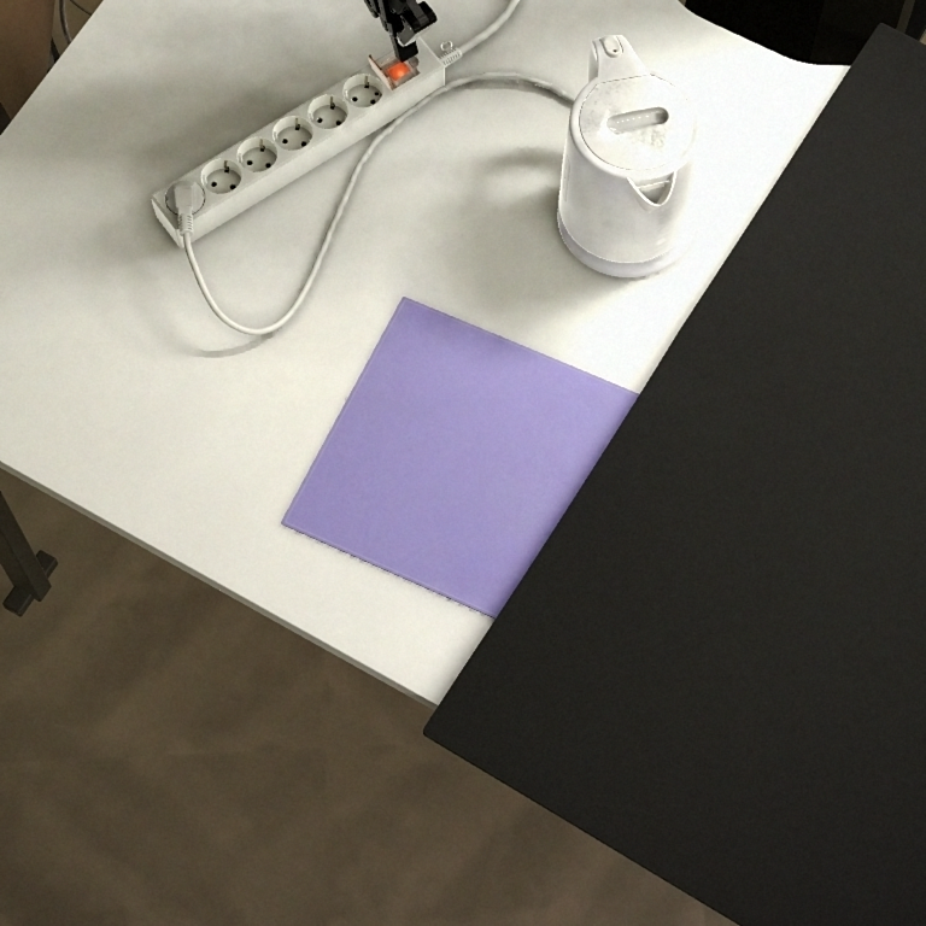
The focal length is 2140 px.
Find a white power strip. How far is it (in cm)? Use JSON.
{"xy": [289, 142], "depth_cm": 213.3}
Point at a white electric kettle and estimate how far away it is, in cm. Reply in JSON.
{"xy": [650, 125], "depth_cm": 195.3}
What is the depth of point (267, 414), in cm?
204.2
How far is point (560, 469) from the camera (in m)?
2.015
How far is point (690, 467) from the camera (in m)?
2.005
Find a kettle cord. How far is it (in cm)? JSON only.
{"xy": [404, 115], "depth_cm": 216.5}
